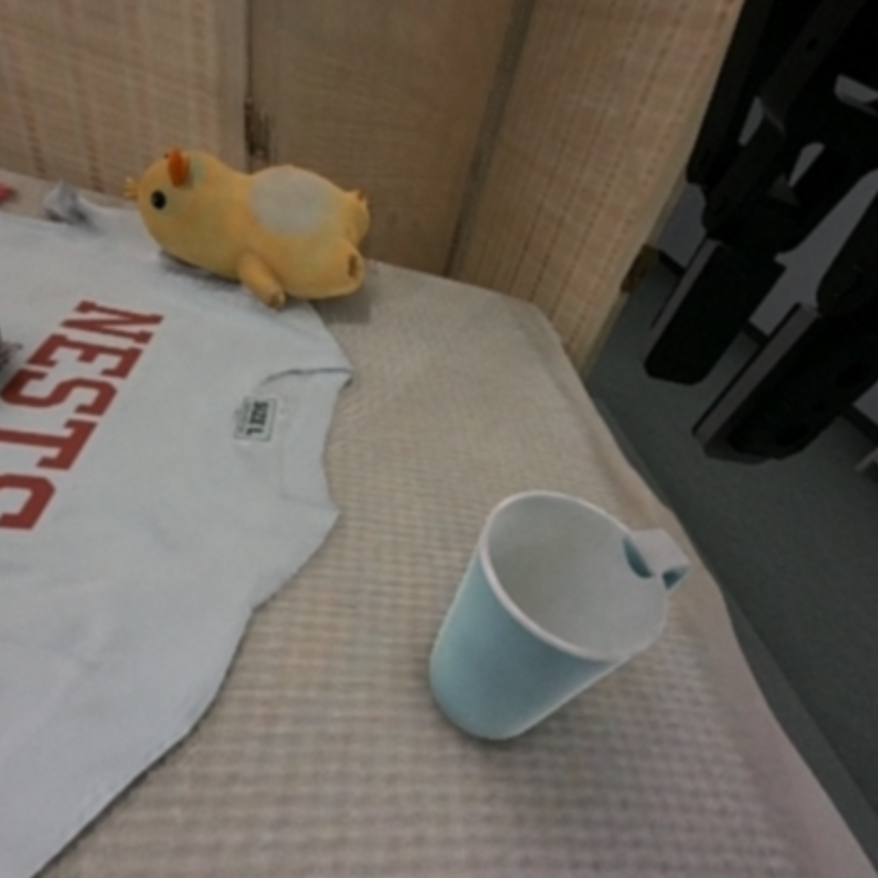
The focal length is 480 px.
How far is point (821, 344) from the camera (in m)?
0.097
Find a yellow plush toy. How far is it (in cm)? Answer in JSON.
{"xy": [320, 222], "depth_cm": 44.0}
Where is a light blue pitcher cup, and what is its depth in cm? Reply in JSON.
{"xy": [578, 587], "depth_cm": 23.7}
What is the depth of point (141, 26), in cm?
48.0
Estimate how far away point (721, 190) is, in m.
0.122
